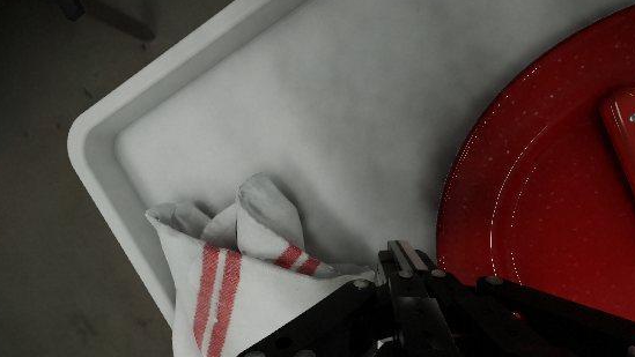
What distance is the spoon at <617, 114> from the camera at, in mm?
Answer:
About 159 millimetres.
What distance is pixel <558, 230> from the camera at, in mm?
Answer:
About 188 millimetres.
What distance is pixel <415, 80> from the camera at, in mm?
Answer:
About 191 millimetres.
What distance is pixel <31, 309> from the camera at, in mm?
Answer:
About 1319 millimetres.
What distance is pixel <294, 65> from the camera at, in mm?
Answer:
About 204 millimetres.
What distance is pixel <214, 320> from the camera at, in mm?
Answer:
About 198 millimetres.
